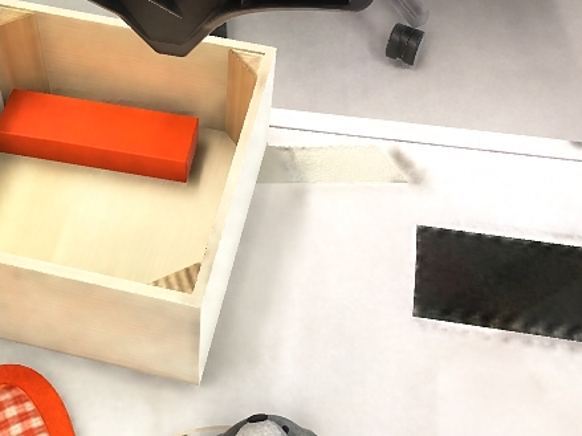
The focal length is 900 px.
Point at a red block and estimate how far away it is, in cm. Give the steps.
Pixel: (167, 133)
Opposite edges: (90, 166), (101, 102)
Size in pixels = √((101 − 90)² + (166 − 102)²) = 65 px
True size ≈ 3.1 cm
Distance = focal length × true size ÷ size in pixels = 900 × 3.1 ÷ 65 = 42.9 cm
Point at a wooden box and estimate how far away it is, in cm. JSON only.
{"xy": [127, 298], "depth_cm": 31.6}
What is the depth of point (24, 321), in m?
0.35
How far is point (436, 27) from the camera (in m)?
1.71
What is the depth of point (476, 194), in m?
0.42
